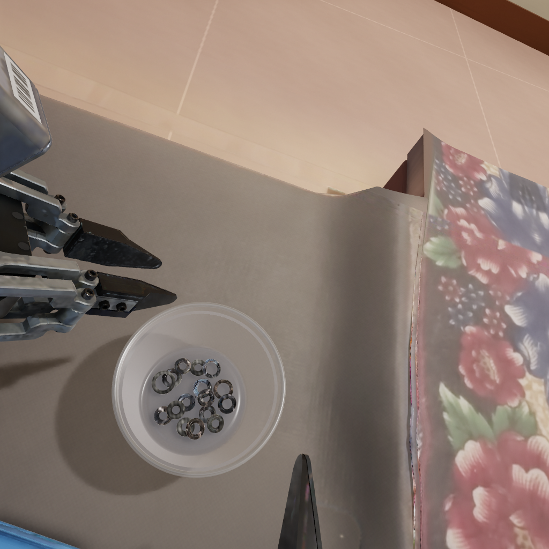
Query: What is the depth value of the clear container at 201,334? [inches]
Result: 12.8 inches.
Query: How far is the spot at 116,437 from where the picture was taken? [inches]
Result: 11.4 inches.
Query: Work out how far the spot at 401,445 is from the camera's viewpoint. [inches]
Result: 12.7 inches.
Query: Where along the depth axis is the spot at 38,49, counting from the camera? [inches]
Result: 27.1 inches.
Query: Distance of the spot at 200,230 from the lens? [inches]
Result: 15.8 inches.
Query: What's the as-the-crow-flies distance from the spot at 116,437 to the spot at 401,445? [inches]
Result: 9.3 inches.
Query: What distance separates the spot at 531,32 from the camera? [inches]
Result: 55.4 inches.
